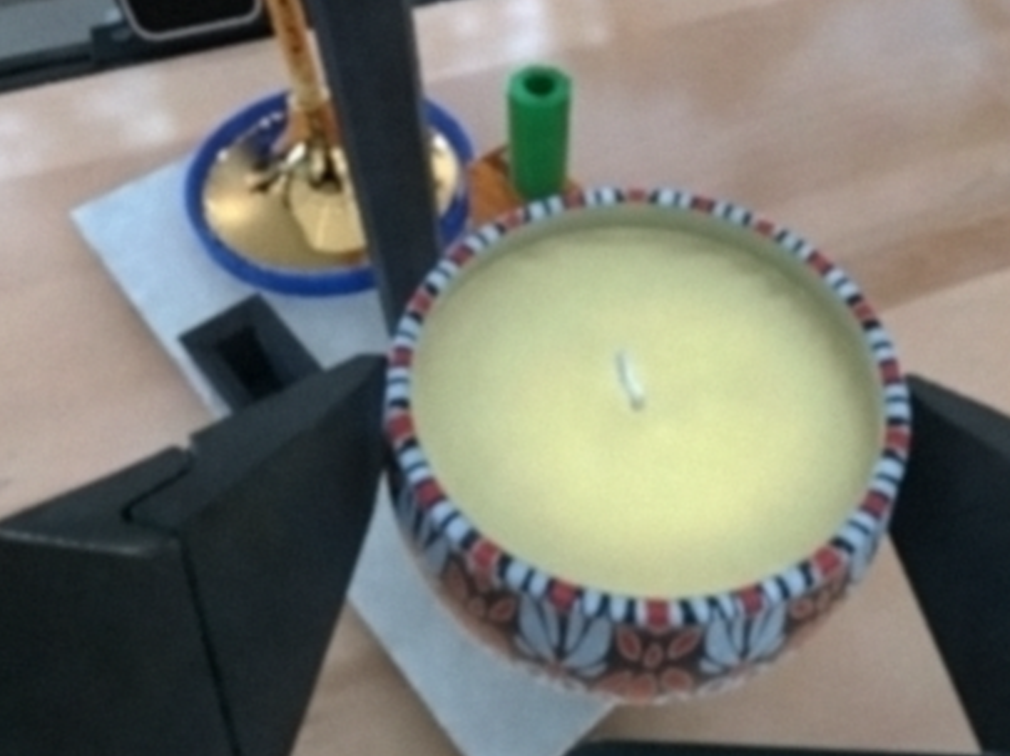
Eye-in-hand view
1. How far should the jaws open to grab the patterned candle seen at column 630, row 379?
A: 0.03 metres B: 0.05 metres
B: 0.05 metres
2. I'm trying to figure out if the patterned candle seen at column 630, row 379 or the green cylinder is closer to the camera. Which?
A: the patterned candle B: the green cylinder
A: the patterned candle
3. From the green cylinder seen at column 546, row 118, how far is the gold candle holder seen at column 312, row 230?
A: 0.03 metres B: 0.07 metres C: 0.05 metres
B: 0.07 metres
